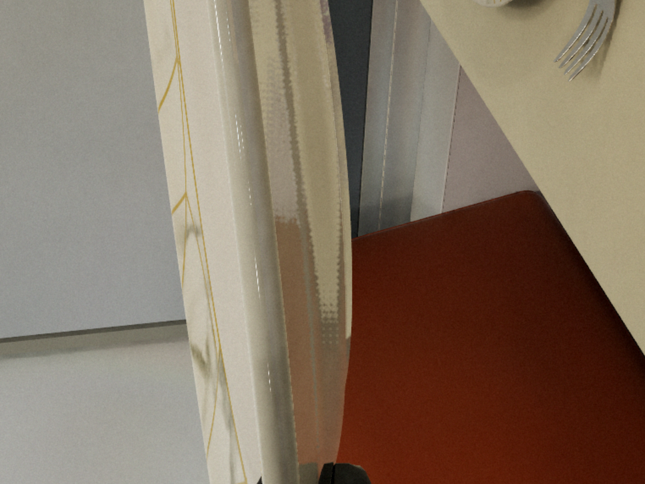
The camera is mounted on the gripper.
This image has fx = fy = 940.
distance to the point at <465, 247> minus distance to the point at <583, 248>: 57.2 cm
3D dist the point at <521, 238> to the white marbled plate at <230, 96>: 106.1 cm
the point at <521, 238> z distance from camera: 109.8 cm
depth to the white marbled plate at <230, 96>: 6.4 cm
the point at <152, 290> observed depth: 118.1 cm
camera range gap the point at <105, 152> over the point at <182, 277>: 75.3 cm
